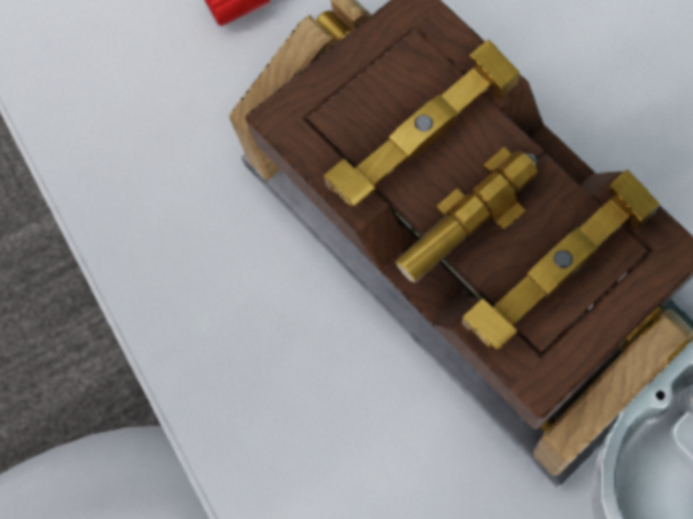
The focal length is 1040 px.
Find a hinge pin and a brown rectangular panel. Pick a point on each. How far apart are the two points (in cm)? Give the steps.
Hinge pin: at (452, 228), depth ≈ 37.2 cm
Brown rectangular panel: at (531, 243), depth ≈ 38.3 cm
Gap in the image plane ≈ 2.9 cm
Depth gap = 38.3 − 37.2 = 1.1 cm
Total distance = √(gap in the image plane² + depth gap²) = √(2.9² + 1.1²) = 3.1 cm
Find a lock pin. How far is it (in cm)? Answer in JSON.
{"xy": [227, 2], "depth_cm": 47.9}
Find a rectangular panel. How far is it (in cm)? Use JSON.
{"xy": [446, 129], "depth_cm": 39.3}
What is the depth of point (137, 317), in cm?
44.8
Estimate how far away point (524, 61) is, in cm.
49.4
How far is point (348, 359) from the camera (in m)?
0.447
